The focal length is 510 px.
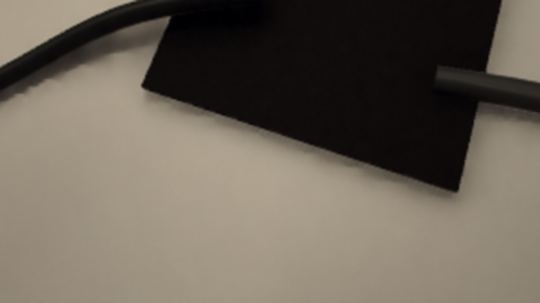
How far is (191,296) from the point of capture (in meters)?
0.113

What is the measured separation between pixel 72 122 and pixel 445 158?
8.8 cm

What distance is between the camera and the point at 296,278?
4.36 inches

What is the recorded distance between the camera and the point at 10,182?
0.409 ft

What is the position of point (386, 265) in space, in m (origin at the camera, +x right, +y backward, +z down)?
(0.023, -0.109, 0.022)

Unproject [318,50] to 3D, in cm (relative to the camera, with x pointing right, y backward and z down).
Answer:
(1.1, -11.6, -2.3)

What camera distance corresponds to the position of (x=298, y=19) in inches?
4.67

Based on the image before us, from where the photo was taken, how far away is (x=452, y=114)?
109 mm

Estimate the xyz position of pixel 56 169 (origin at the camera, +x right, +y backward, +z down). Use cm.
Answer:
(-5.3, -12.4, 0.4)

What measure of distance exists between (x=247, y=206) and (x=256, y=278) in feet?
0.049

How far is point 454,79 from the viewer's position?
0.107 metres

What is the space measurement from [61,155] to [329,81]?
6.8cm

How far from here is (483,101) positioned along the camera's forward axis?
0.109 meters

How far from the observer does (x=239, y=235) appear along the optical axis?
4.49 inches

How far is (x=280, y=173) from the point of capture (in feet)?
0.379
